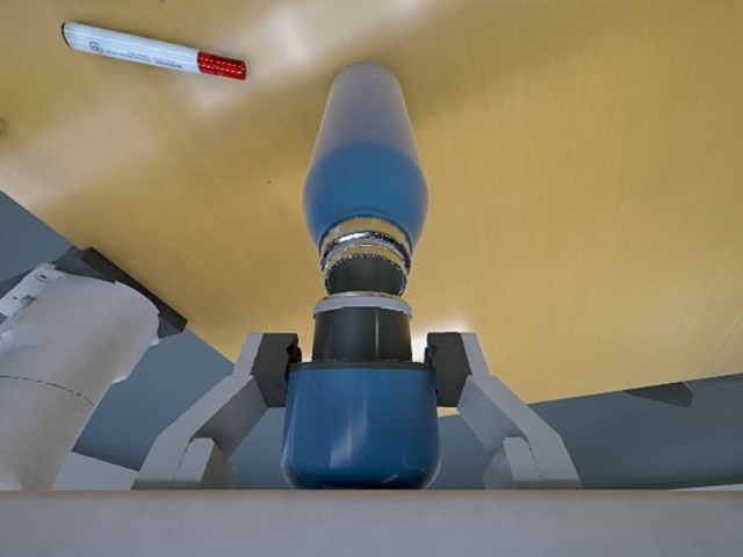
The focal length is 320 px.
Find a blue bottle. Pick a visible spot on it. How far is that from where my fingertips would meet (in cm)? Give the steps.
Where the fingertips would meet: at (362, 341), depth ≈ 10.7 cm
Blue bottle: at (362, 192), depth ≈ 13.3 cm
Forward = object depth - fingertip depth = 13.3 - 10.7 = 2.6 cm
Right of the fingertips ≈ -0.1 cm
Down from the fingertips ≈ -5.8 cm
Total distance = sqrt(forward^2 + right^2 + down^2) = sqrt(2.6^2 + (-0.1)^2 + (-5.8)^2) = 6.4 cm
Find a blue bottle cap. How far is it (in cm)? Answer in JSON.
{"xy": [346, 409], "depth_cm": 7.2}
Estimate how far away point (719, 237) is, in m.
0.414
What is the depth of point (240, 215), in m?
0.382
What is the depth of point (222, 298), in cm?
48.9
